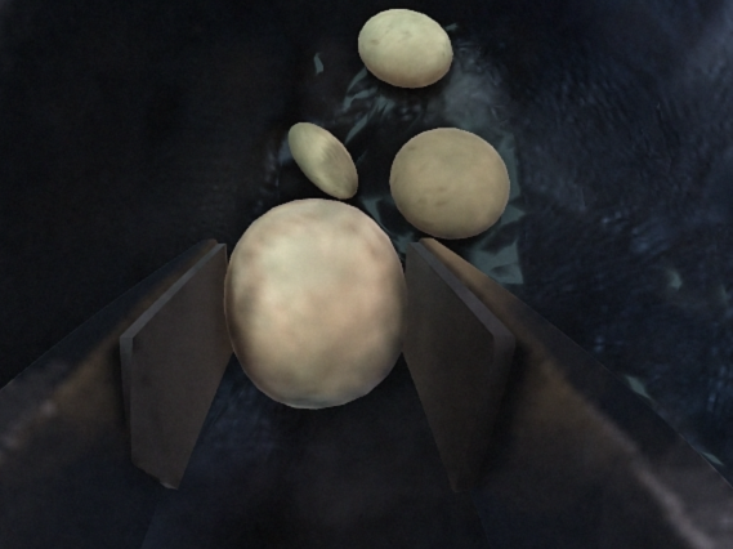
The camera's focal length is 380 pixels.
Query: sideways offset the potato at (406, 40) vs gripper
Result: Right 3.0 centimeters.
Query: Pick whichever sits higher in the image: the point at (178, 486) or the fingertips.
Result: The fingertips.
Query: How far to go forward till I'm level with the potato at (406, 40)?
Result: ~4.1 centimeters.
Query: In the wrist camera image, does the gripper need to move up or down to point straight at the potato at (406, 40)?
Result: Up.
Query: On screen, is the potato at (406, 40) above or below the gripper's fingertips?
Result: Above.
